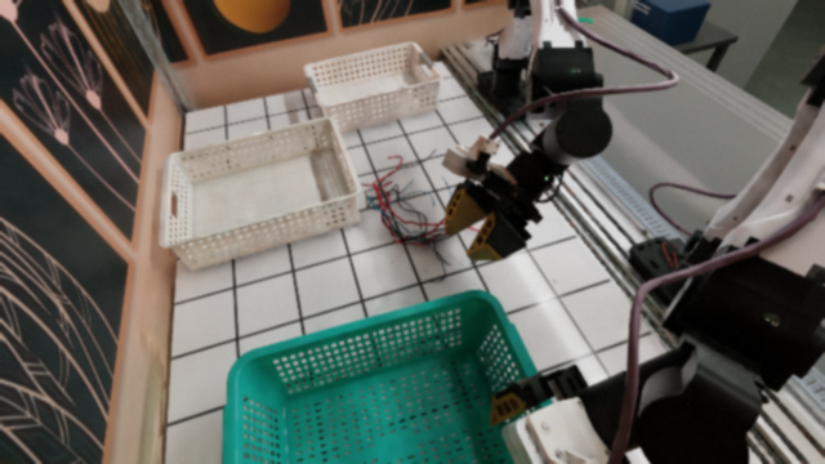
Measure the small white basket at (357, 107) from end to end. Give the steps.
Real size ≈ 29.7 cm
Opposite edges: (316, 100), (439, 70)
Size in the image = √((439 - 316)² + (100 - 70)²) = 127 px
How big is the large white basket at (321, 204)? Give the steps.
Real size ≈ 34.2 cm
Opposite edges: (159, 218), (352, 163)
Size in the image = √((352 - 159)² + (218 - 163)²) = 201 px
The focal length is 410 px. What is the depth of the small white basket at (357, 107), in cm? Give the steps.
Depth = focal length × real size / size in the image = 410 × 29.7 / 127 = 95.9 cm
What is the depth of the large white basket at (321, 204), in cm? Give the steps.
Depth = focal length × real size / size in the image = 410 × 34.2 / 201 = 69.8 cm
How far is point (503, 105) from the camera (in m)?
0.975
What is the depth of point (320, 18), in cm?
105.9
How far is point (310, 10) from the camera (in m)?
1.038
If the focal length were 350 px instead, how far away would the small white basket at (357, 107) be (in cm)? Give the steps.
Depth = focal length × real size / size in the image = 350 × 29.7 / 127 = 81.9 cm
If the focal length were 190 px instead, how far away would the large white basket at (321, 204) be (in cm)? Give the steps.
Depth = focal length × real size / size in the image = 190 × 34.2 / 201 = 32.3 cm
